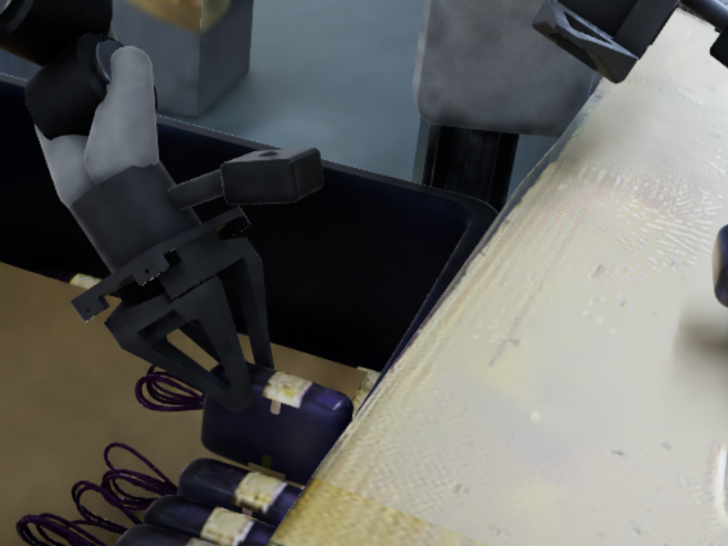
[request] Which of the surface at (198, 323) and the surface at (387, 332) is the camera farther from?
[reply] The surface at (387, 332)
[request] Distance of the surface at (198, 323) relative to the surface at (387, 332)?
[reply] 21 centimetres
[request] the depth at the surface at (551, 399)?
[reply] 42 centimetres
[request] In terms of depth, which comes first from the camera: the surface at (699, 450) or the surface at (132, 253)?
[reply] The surface at (699, 450)
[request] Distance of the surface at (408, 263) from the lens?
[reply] 75 centimetres
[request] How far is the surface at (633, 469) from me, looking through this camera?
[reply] 38 centimetres
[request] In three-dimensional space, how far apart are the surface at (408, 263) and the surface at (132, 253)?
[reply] 25 centimetres
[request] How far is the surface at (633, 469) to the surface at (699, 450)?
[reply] 4 centimetres
